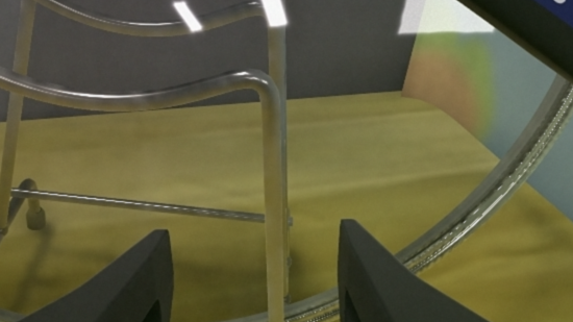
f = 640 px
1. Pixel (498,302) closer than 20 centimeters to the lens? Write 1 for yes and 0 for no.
0
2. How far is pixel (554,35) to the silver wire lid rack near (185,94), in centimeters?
Around 7.9 centimeters.
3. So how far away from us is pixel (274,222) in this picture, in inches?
Its depth is about 6.3 inches.
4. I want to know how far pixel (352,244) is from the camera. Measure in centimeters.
Pixel (352,244) sits about 10.8 centimeters away.
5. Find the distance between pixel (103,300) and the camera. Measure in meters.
Looks like 0.091 meters.
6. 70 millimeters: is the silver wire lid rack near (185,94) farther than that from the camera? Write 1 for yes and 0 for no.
1
